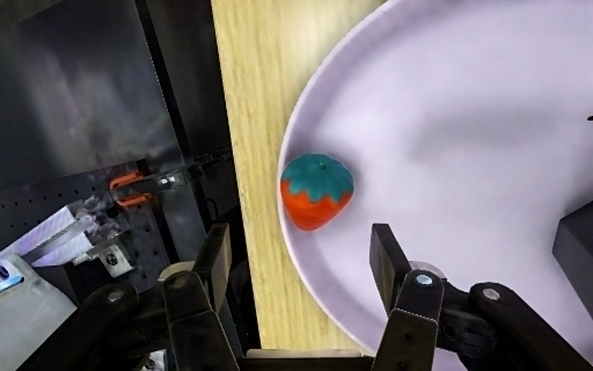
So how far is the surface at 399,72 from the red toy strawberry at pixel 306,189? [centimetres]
8.6

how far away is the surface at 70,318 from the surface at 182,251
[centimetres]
25.2

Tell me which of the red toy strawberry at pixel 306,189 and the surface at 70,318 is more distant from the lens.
red toy strawberry at pixel 306,189

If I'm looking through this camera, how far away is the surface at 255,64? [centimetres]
22.0

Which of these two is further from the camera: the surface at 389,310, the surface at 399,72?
surface at 399,72

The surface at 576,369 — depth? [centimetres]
7.5

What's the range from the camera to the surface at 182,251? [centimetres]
33.5

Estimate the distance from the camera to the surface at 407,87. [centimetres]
19.1

